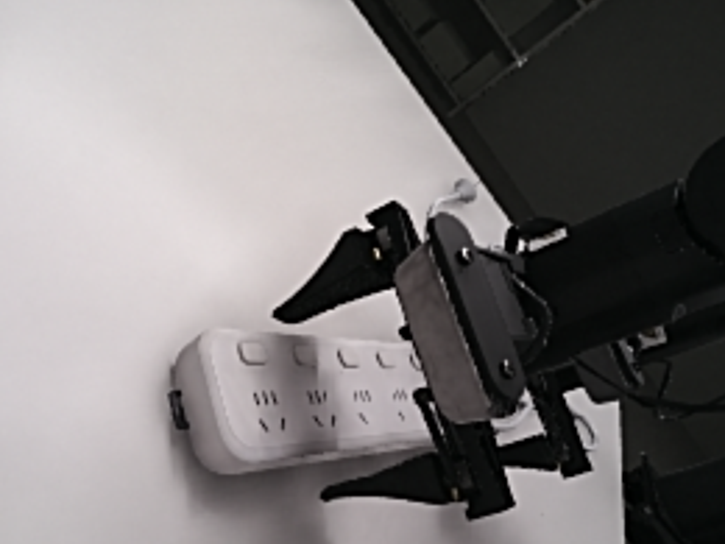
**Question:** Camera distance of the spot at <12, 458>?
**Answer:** 22.7 centimeters

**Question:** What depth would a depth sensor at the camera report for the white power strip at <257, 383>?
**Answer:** 31.5 centimeters

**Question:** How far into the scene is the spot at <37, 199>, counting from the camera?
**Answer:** 30.2 centimeters

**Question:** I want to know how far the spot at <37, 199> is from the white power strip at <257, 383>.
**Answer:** 14.4 centimeters

